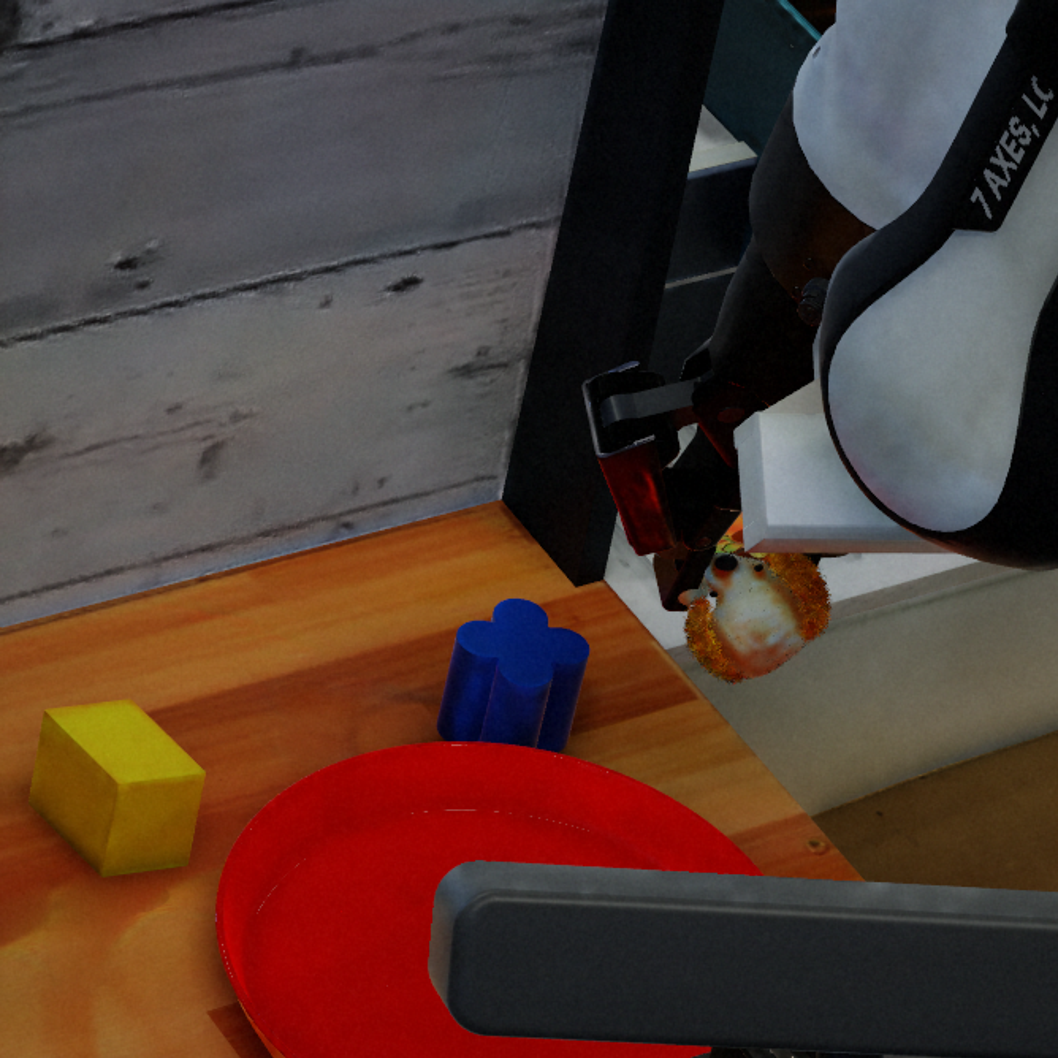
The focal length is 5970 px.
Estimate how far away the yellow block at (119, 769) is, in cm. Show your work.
Real size ≈ 5.5 cm
Edge pixels: (101, 876), (132, 700)
Size in the image = sqrt((132 - 101)^2 + (876 - 700)^2) = 179 px
Distance = focal length * real size / size in the image = 5970 * 5.5 / 179 = 183.4 cm
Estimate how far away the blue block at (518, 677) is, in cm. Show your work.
Real size ≈ 4.3 cm
Edge pixels: (450, 662), (579, 691)
Size in the image = sqrt((579 - 450)^2 + (691 - 662)^2) = 132 px
Distance = focal length * real size / size in the image = 5970 * 4.3 / 132 = 194.5 cm
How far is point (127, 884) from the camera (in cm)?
183.2
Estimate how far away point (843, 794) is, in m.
2.088
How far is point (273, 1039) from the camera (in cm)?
176.1
